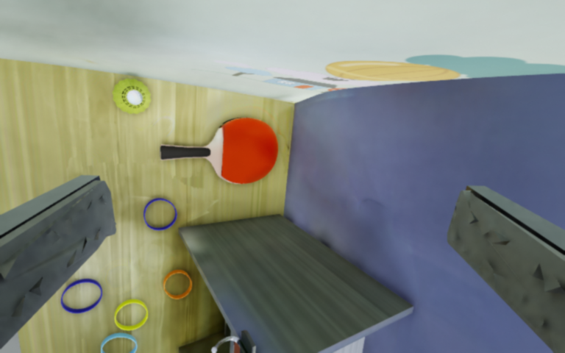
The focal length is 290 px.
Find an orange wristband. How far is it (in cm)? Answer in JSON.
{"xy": [179, 271], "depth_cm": 64.2}
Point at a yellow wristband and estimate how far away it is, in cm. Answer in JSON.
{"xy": [142, 321], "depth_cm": 62.6}
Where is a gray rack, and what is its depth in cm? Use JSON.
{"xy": [293, 313], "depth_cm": 39.0}
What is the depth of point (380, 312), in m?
0.41
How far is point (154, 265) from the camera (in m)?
0.61
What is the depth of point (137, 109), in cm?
50.6
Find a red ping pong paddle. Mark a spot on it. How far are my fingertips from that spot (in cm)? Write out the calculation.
Where the fingertips would meet: at (282, 211), depth: about 7.2 cm
Red ping pong paddle: at (239, 157), depth: about 64.0 cm
Forward = object depth - fingertip depth = 64.0 - 7.2 = 56.8 cm
Right of the fingertips: about -9.6 cm
Down from the fingertips: about -5.2 cm
Distance = sqrt(forward^2 + right^2 + down^2) = sqrt(56.8^2 + (-9.6)^2 + (-5.2)^2) = 57.8 cm
